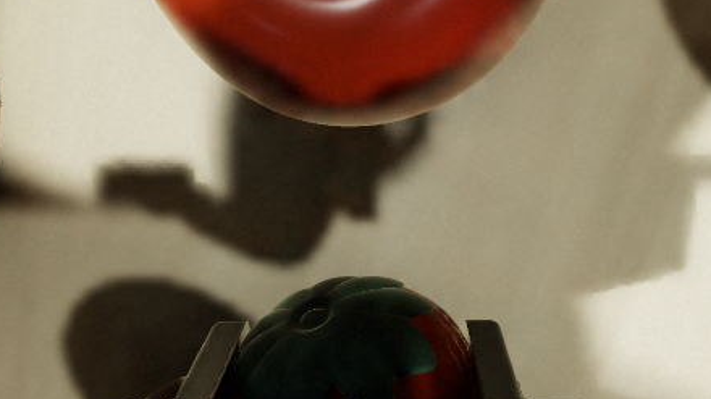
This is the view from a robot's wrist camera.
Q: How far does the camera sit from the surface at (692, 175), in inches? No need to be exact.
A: Depth: 7 in.
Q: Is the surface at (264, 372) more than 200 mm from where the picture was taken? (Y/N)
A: N
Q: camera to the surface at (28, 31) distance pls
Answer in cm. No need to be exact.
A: About 18 cm.
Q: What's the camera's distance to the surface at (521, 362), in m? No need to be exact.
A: Roughly 0.20 m.
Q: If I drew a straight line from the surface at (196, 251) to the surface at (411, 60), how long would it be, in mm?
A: It comes to 103 mm.
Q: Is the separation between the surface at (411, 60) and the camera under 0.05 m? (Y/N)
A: N
